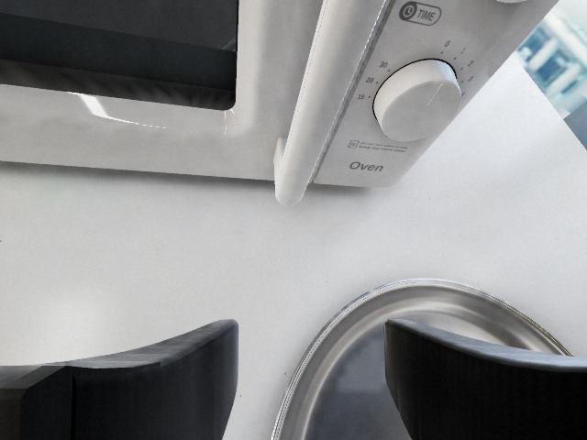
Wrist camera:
checking depth order, the surface at [502, 118] or the surface at [512, 289] nearer the camera? The surface at [512, 289]
depth of the surface at [87, 359]
Measure in millimeters. 43 millimeters
How far is the surface at [178, 212] from where the picture was taken, in millimeters? 219 millimeters
Which object, the surface at [418, 211] or the surface at [170, 270], has more distance to the camera? The surface at [418, 211]
Between the surface at [170, 270] and the surface at [87, 359], how far is it, in millimeters? 163 millimeters
Using depth, how far is the surface at [502, 118] from the surface at [418, 211], in millimeters? 242 millimeters
